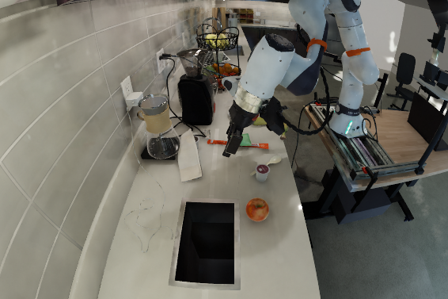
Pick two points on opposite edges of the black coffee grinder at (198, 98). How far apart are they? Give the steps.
Actual span: about 14.9 cm
Edge pixels: (181, 101), (214, 97)
Apparent span = sqrt((214 - 181)^2 + (101 - 97)^2) = 33 px
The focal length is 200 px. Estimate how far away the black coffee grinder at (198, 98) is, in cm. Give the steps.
Depth = focal length * actual span / apparent span = 200 * 14.9 / 33 = 90.3 cm
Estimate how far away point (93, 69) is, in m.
0.45
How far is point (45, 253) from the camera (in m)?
0.25
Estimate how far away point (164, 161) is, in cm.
77.6
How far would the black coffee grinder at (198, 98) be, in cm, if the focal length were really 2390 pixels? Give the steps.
Depth = focal length * actual span / apparent span = 2390 * 14.9 / 33 = 1079.1 cm
